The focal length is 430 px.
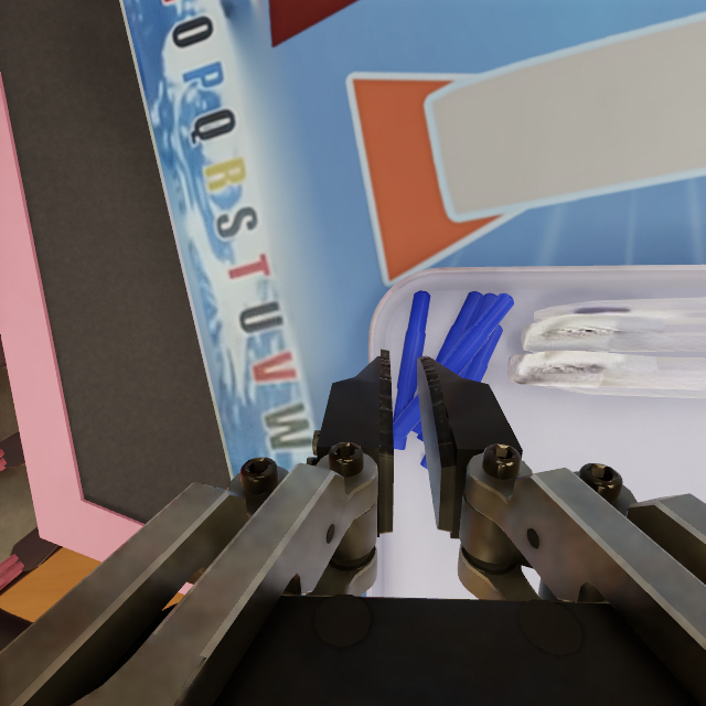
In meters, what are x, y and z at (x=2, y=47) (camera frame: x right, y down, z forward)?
(-0.316, -0.276, 0.393)

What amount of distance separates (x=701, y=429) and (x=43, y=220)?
0.49 meters

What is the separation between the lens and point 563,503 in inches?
1.97

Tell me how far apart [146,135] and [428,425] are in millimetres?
437

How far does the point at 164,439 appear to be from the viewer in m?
0.40

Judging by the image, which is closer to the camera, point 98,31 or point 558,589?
point 558,589

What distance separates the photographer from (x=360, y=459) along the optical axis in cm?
6.6

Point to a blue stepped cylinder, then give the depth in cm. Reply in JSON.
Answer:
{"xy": [492, 317], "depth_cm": 14.3}

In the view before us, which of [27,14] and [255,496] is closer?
[255,496]

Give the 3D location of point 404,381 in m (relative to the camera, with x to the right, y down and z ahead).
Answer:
(0.018, 0.010, 0.151)

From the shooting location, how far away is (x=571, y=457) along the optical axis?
149mm

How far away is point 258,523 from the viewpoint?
0.157 feet

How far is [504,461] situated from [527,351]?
3.82 inches

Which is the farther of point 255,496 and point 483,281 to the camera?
point 483,281

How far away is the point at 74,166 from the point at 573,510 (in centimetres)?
48.5

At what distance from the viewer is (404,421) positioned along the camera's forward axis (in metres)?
0.15

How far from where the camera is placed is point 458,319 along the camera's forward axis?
0.15 m

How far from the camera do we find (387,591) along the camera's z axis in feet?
0.51

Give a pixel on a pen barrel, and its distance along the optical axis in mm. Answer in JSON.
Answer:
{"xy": [667, 307], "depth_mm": 136}
